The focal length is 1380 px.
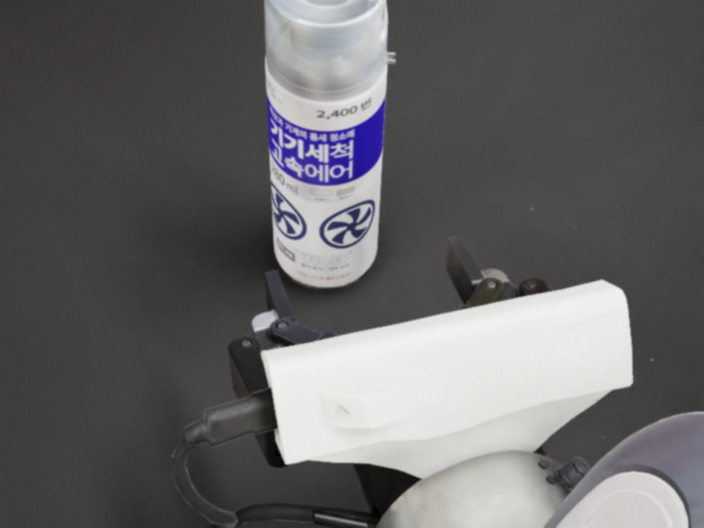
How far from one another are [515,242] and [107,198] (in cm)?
24.5

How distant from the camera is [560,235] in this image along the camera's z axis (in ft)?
2.688

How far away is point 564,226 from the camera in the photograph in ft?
2.700

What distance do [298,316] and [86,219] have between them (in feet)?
0.473

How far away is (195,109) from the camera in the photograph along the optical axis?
0.872 meters

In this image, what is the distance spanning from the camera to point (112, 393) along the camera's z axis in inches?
29.57

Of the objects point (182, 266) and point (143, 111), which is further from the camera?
point (143, 111)

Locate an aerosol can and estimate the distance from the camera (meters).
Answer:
[328,158], 0.694 meters

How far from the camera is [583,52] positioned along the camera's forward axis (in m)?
0.907

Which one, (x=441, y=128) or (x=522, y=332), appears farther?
(x=441, y=128)

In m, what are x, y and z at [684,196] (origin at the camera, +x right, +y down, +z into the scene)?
(0.202, -0.041, 0.838)

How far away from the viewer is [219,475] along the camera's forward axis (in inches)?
28.49

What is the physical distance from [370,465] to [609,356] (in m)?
0.111

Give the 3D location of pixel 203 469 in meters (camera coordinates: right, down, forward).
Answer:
(-0.078, 0.108, 0.725)

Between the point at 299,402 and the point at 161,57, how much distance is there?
471mm

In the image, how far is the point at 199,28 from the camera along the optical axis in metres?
0.913

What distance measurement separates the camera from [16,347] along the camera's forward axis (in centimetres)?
76.7

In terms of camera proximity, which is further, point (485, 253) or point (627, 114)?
point (627, 114)
